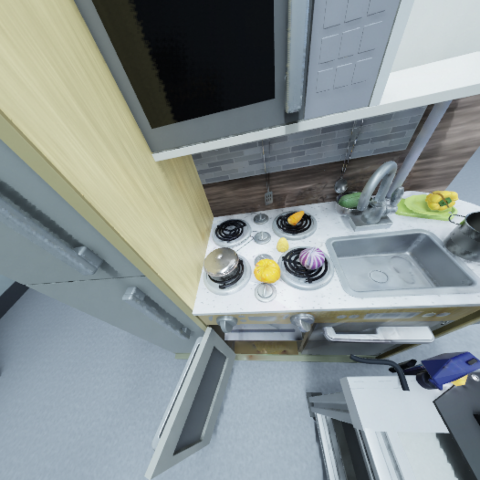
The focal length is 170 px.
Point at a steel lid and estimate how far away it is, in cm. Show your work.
Position in the image: (216, 263)
Opposite edges: (204, 260), (237, 260)
Apparent span = 237 - 204 = 33 px
Actual span ≈ 8.5 cm
Depth = focal length × actual span / apparent span = 170 × 8.5 / 33 = 43.8 cm
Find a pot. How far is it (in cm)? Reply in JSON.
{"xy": [477, 245], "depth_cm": 33.8}
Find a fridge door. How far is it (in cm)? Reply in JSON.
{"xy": [100, 299], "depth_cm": 39.3}
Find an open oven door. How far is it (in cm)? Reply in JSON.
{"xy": [177, 431], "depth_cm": 39.2}
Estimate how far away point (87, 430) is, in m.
0.754
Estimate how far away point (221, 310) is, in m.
0.402
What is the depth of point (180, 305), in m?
0.384
